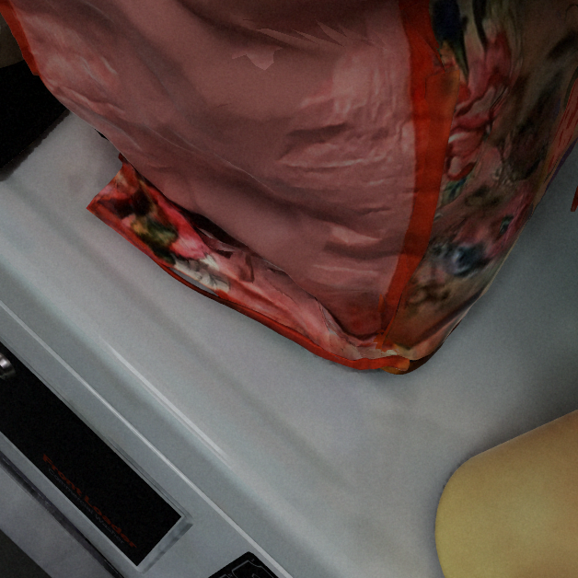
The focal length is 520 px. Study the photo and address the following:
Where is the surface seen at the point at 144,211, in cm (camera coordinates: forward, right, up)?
(28.2, -7.9, 4.2)

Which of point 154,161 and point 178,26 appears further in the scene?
point 154,161

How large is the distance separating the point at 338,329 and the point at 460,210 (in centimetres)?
9.5

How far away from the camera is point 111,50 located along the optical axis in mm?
191

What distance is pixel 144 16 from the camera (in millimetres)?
153

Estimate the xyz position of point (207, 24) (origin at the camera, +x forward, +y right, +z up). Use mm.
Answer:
(155, -24, 78)

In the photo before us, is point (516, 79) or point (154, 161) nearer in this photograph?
point (516, 79)

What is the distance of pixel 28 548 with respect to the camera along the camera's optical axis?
1.539 feet

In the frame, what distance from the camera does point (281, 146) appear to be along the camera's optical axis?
0.187 m

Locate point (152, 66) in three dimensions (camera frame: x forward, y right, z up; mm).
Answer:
(177, -46, 75)

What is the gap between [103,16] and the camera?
178 millimetres

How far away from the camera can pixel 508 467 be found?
0.697ft

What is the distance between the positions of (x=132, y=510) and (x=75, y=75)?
25.2cm

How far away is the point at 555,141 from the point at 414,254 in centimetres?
9.4

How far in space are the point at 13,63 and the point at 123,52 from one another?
0.422 ft

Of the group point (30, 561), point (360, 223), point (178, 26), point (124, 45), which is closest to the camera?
point (178, 26)

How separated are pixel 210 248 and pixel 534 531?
0.190m

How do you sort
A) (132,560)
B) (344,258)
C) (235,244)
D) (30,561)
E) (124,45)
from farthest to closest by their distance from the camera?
(30,561) → (132,560) → (235,244) → (344,258) → (124,45)

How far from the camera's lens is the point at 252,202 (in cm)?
24.4

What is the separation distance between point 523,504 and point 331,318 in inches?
4.99

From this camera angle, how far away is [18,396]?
1.092 ft

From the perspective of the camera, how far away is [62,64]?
218 mm

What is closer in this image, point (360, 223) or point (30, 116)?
point (360, 223)
